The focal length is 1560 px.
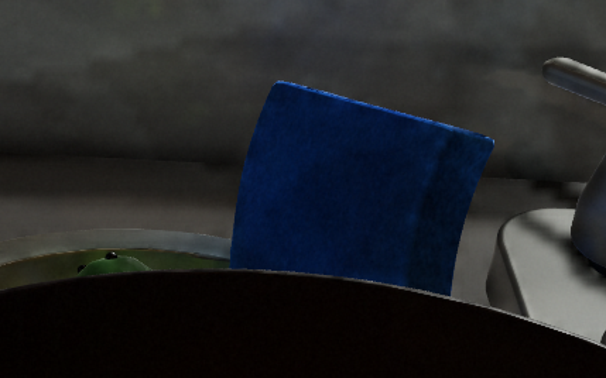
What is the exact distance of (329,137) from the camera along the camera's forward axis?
37.8 centimetres

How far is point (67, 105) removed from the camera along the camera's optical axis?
443 millimetres

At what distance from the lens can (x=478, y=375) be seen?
233 mm

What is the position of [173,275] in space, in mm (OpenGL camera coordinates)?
(-19, -13, -231)

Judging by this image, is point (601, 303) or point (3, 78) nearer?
point (601, 303)

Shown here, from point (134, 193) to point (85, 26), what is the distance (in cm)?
4.9

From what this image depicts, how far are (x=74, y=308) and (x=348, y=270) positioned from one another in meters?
0.147

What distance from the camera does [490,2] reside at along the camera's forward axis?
43.5 cm

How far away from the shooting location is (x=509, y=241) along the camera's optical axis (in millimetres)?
399

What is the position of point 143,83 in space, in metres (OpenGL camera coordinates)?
(-0.045, 0.030, -0.441)

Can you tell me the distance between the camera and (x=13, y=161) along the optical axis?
444mm

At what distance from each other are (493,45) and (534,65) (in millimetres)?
14

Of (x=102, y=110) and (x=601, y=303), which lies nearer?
(x=601, y=303)

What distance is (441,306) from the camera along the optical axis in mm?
232

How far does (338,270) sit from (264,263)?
2.6cm

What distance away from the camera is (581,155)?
46.1cm

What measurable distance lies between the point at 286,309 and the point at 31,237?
18.4cm

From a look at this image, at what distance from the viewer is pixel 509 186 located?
0.458m

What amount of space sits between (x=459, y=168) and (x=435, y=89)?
9.2 cm

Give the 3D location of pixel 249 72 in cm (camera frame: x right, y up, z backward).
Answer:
(-1.5, 3.3, -44.1)
